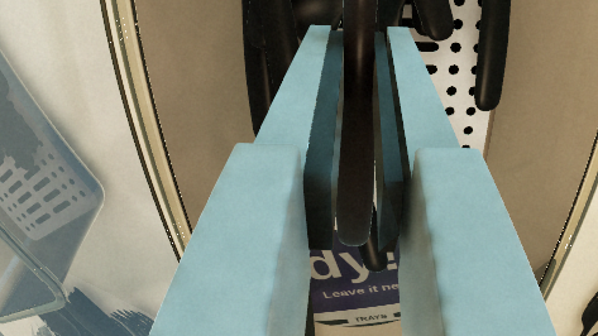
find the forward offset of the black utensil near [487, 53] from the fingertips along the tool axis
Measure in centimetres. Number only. 4.3
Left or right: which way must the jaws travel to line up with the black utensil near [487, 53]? right
